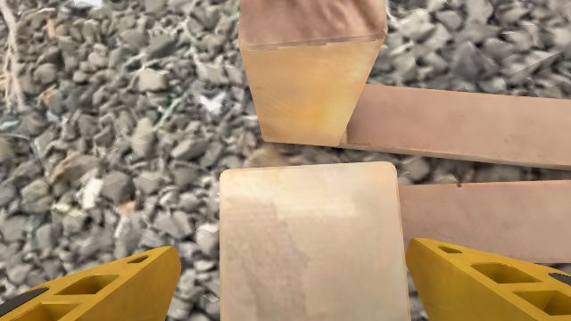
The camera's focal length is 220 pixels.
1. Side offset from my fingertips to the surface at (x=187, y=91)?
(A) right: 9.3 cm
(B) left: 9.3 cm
B
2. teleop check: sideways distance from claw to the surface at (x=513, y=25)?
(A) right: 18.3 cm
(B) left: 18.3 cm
A
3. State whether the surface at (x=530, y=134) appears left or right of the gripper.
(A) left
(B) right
B
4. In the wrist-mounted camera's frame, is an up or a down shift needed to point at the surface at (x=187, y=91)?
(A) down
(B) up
B
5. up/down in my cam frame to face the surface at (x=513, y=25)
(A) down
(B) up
B
